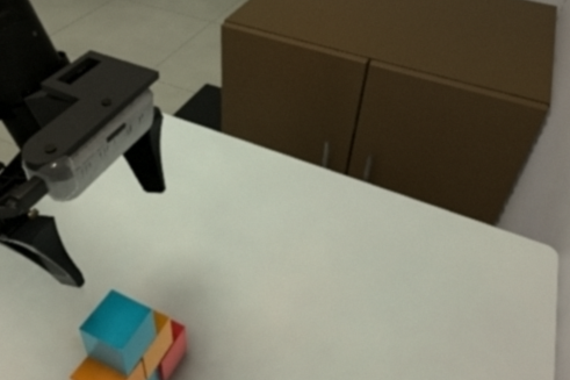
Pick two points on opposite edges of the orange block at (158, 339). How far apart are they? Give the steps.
Real size ≈ 5.3 cm
Edges: (150, 375), (165, 315)
Size in pixels = √((165 - 150)² + (375 - 315)²) = 62 px
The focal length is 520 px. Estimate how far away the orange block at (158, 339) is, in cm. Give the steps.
Distance = focal length · real size / size in pixels = 520 · 5.3 / 62 = 44.5 cm
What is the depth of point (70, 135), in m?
0.27
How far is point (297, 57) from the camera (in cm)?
111.6
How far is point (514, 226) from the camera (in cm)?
93.3
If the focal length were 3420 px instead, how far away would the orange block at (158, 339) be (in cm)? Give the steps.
Distance = focal length · real size / size in pixels = 3420 · 5.3 / 62 = 292.4 cm
